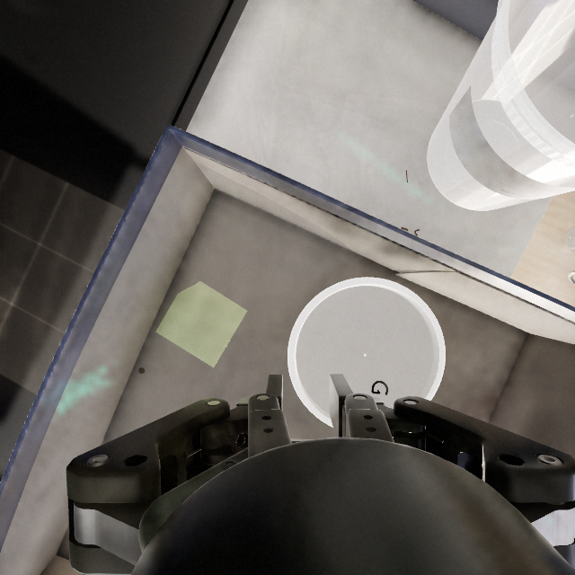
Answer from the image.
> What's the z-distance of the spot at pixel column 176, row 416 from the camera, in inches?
5.0 in
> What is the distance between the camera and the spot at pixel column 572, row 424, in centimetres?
21.8 cm
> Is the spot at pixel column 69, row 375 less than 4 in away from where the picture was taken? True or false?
False
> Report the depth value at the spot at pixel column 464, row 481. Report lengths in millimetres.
51 mm
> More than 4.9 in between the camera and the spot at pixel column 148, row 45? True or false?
True
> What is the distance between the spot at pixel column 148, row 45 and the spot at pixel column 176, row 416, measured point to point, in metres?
0.185 m
